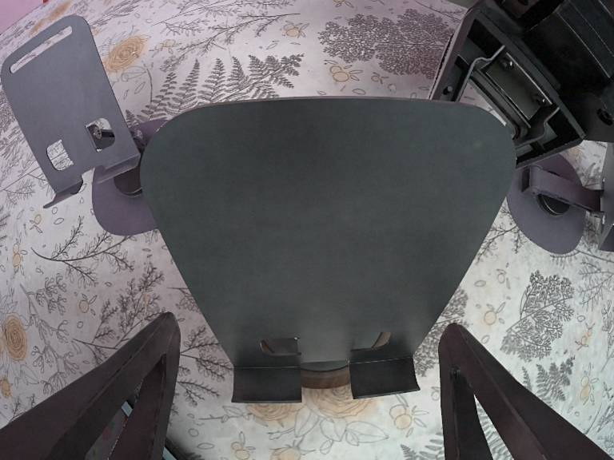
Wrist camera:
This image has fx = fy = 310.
The grey phone stand located at 79,77 is at a depth of 4 inches.
Between pixel 237,295 and pixel 425,95, the greater distance from the camera belongs to pixel 425,95.
Relative to the camera, pixel 320,5 sits at a depth of 9 inches.
